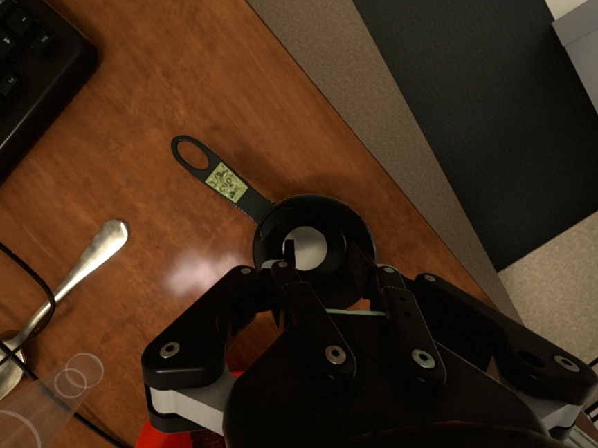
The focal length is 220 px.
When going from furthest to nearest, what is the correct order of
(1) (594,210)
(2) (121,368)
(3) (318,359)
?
(1) (594,210), (2) (121,368), (3) (318,359)

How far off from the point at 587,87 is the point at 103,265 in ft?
5.578

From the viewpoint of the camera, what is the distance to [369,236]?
0.160 metres

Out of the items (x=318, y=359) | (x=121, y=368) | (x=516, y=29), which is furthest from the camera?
(x=516, y=29)

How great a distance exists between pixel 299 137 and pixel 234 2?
11.8 centimetres

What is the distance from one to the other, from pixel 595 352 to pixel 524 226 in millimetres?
702

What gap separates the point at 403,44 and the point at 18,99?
1174mm

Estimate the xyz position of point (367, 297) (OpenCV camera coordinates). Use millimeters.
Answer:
(38, 42, 136)

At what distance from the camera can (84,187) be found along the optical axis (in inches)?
6.86

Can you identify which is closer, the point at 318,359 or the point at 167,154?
the point at 318,359

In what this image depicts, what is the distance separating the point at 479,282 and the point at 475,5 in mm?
1163

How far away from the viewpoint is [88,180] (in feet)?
0.571

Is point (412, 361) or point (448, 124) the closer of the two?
point (412, 361)

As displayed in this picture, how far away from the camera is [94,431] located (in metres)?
0.199

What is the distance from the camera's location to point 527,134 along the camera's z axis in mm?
993

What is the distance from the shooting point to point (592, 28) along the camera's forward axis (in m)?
0.858

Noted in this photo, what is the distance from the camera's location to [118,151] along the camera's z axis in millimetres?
173

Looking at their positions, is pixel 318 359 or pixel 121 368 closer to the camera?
pixel 318 359

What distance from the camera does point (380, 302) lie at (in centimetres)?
10.5

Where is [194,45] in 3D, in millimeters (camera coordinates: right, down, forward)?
(-85, -145, 166)

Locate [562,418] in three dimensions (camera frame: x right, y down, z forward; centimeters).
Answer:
(7.9, 5.8, 7.7)

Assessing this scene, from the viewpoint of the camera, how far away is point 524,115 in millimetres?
980

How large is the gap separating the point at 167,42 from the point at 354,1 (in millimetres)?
1071
